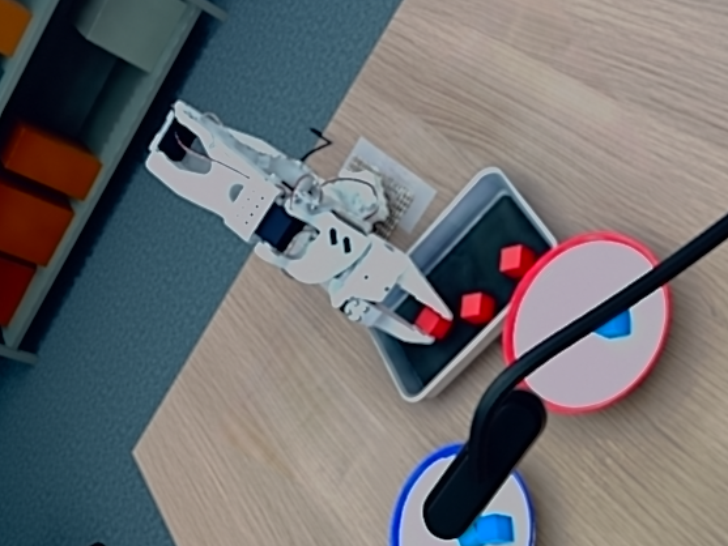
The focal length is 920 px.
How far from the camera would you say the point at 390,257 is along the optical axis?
76.4 cm

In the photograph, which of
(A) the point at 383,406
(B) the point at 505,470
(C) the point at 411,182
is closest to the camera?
(B) the point at 505,470

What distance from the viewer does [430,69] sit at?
0.983 metres

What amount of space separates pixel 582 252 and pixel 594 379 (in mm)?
100

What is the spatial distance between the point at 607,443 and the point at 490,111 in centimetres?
35.5

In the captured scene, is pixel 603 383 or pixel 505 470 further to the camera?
pixel 603 383

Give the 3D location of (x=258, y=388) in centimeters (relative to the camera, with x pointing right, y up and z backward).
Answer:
(-11.9, -12.9, -101.5)

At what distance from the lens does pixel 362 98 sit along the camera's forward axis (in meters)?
1.055

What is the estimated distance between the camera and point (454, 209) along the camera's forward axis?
2.780ft

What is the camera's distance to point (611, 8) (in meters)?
0.830

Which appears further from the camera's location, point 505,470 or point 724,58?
point 724,58

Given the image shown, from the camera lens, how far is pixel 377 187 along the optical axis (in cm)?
93.8

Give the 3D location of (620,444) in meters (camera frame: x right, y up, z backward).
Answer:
(0.187, -0.126, -0.678)

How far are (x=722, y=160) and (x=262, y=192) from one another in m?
0.352

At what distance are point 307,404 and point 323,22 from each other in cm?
186.4

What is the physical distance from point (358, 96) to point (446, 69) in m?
0.133

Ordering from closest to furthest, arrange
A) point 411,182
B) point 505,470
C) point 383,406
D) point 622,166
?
point 505,470 < point 622,166 < point 383,406 < point 411,182

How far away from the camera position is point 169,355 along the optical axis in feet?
8.594

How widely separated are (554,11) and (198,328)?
1.841 meters

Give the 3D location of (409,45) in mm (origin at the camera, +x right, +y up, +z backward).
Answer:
(49, 250, -1024)

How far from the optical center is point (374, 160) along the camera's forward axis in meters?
1.001

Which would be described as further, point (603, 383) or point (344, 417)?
point (344, 417)

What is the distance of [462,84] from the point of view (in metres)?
0.939
